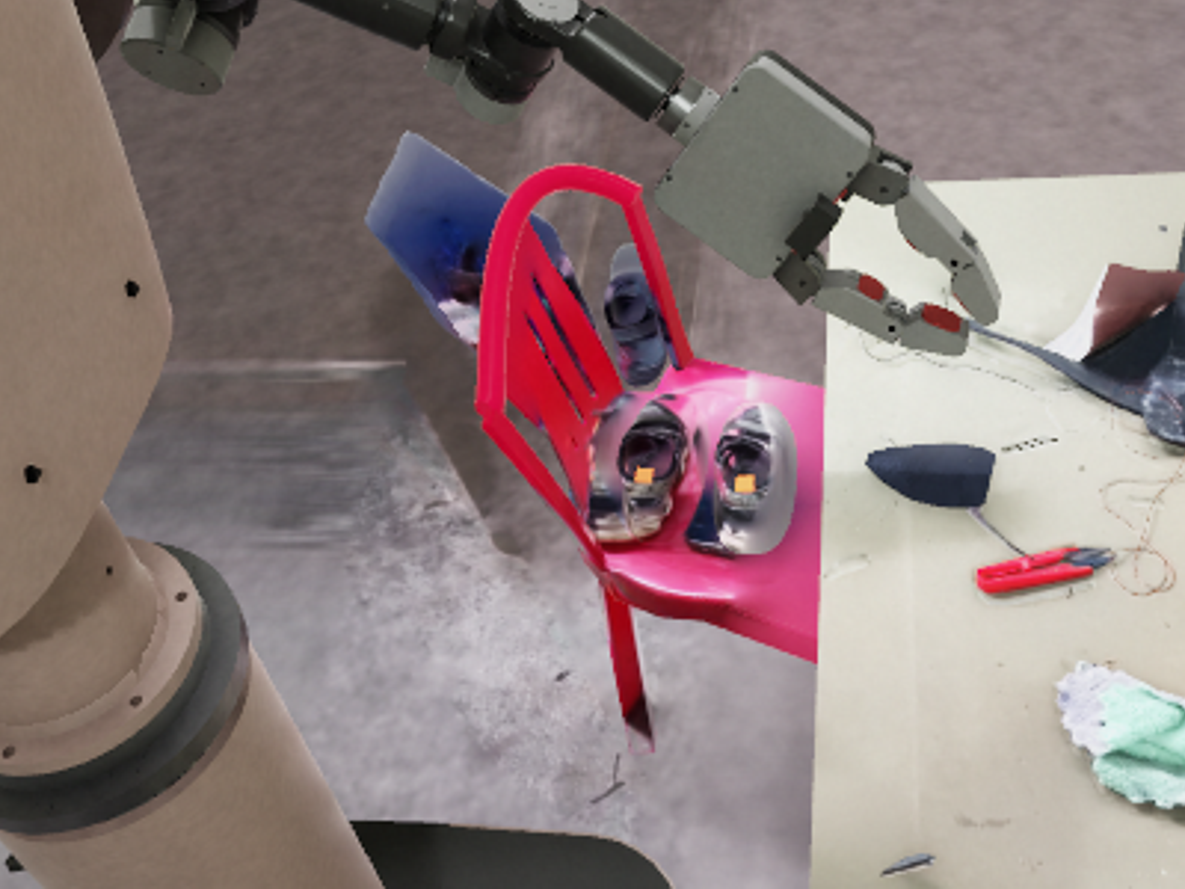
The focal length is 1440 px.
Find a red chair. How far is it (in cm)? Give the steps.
Pixel: (765, 603)
Edge pixels: (546, 169), (759, 642)
Size in pixels = √((759 - 546)² + (642 - 169)²) = 519 px
Actual size ≈ 54.1 cm
Distance from the camera = focal length · actual size / size in pixels = 1440 · 54.1 / 519 = 150.1 cm
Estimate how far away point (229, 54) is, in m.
1.031
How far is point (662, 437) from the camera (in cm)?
149.5
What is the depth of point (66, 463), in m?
0.556
